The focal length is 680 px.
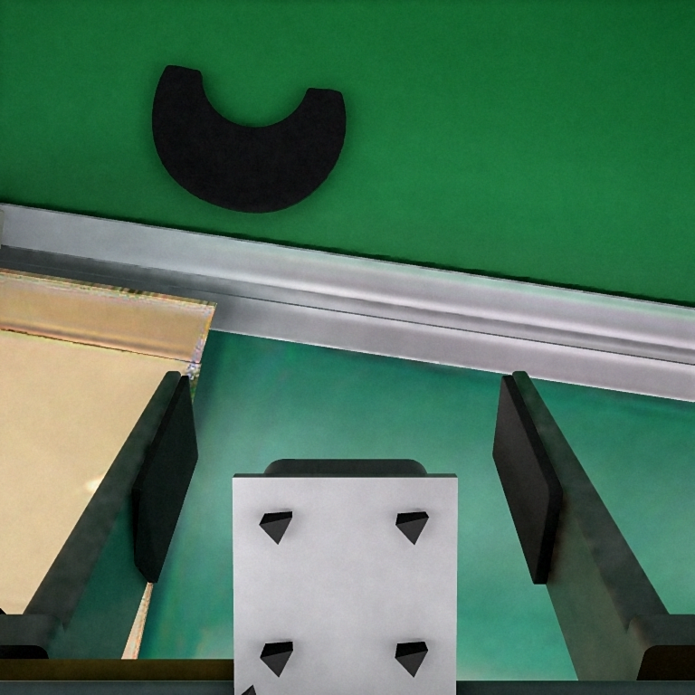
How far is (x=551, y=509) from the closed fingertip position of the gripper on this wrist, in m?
0.069

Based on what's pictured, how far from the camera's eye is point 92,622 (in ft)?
0.412

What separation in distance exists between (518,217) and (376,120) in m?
0.075

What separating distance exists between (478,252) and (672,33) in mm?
127

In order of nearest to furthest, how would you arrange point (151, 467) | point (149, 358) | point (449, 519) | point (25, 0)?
point (449, 519), point (151, 467), point (149, 358), point (25, 0)

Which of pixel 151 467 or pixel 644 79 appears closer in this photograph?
pixel 151 467

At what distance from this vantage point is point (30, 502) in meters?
0.277

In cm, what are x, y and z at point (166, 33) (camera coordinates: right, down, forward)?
(-7.8, -13.6, 29.3)

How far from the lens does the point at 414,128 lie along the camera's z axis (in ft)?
0.970

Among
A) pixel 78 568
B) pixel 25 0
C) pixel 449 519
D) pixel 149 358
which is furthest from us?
pixel 25 0

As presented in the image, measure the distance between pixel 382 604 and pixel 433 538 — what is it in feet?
0.033

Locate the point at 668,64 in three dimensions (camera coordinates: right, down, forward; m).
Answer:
(0.140, -0.123, 0.295)

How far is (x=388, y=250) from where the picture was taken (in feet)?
0.977

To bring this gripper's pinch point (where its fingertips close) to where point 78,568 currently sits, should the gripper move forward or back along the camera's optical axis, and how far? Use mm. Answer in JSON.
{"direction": "back", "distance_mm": 74}

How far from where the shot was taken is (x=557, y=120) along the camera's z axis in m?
0.296

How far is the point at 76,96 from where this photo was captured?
0.965 feet

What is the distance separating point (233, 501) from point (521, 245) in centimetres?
24.3

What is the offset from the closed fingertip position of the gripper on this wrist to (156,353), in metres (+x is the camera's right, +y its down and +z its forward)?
(-0.076, -0.018, 0.072)

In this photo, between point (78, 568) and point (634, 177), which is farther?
point (634, 177)

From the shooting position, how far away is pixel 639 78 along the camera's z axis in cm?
29.6

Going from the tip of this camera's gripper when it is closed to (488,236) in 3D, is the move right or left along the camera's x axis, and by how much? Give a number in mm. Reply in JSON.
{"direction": "right", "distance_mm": 62}

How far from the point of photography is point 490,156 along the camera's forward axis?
0.296 meters

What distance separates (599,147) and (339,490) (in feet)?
0.867

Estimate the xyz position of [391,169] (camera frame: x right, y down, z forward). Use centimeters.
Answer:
(1.9, -7.8, 29.6)

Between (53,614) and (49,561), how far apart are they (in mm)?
185

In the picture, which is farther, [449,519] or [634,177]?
[634,177]

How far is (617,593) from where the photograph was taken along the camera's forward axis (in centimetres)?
12.0
